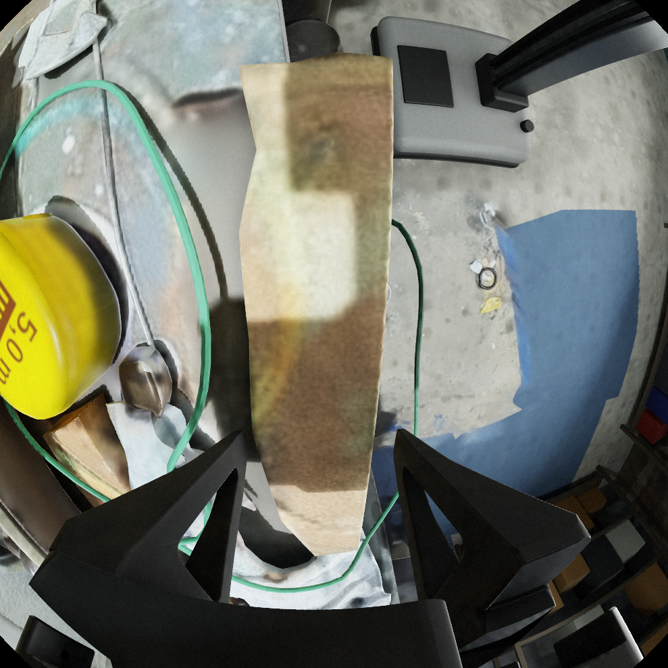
Query: does the wooden board strip at pixel (306, 435) exceed 0.052 m in distance from the camera
Result: Yes.
Query: Which has the lower depth value, the thin metal rod at pixel (110, 182) or the surface at (633, 165)?
Result: The thin metal rod at pixel (110, 182) is nearer the lens.
Query: Estimate the true distance between the green wire at pixel (171, 463) and the thin metal rod at pixel (110, 182).
Result: approx 0.107 m
Query: Tell me the distance from the camera to the green wire at pixel (171, 463).
Result: Approximately 0.100 m.
Query: Tell me the distance from the viewpoint to the surface at (296, 447).
Result: 0.107 m, roughly.
Query: Work out how far the surface at (296, 447) is from the wooden board strip at pixel (306, 435).
Result: Straight line: 0.007 m.
Query: Find the distance between the surface at (127, 183) and the camera.
Result: About 0.084 m.
Query: Please determine whether the surface at (392, 6) is closer to the camera than the surface at (205, 185).
Result: No.
